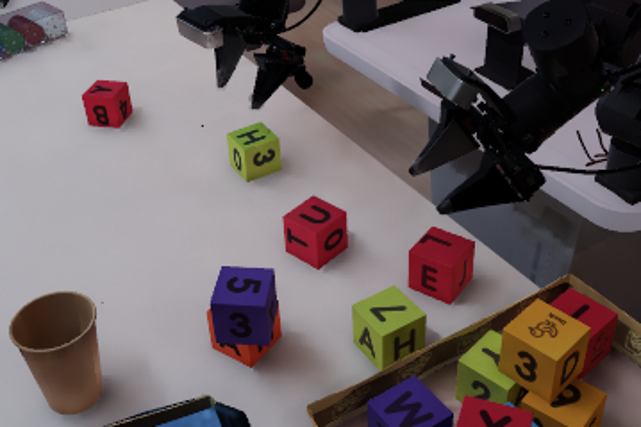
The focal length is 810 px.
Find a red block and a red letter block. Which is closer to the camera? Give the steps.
Red block: pixel (450, 261), depth ≈ 80.9 cm
Red letter block: pixel (109, 95), depth ≈ 115.8 cm
Depths: 80.9 < 115.8
Answer: red block
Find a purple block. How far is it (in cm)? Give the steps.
Pixel: (234, 311)
Endpoints: (241, 344), (245, 268)
Size in the image = sqrt((245 - 241)^2 + (344 - 268)^2) = 76 px
Actual size ≈ 6.9 cm
Distance = focal length * actual size / size in the image = 810 * 6.9 / 76 = 73.5 cm
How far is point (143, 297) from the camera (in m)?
0.871
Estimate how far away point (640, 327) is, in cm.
72.4
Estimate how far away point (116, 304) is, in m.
0.864
